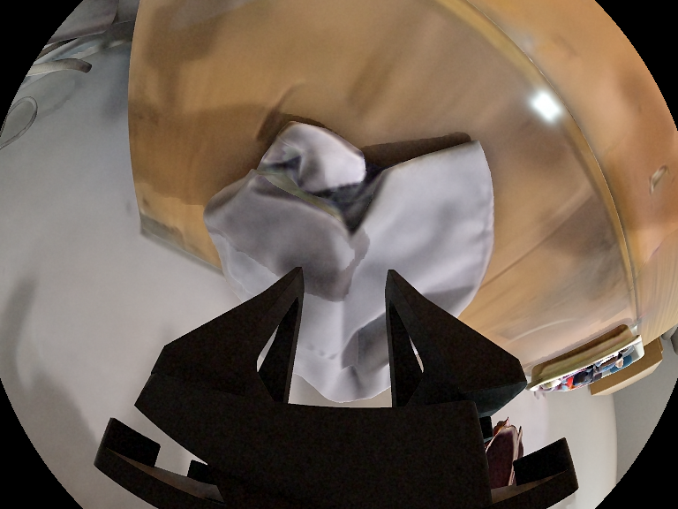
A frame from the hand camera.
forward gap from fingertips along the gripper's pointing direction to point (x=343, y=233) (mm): 11
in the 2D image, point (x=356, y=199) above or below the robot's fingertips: above
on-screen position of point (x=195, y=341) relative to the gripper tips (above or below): below
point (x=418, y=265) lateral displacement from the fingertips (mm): 42 to the right
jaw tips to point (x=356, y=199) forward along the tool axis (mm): 39
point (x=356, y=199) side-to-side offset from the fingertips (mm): 5 to the right
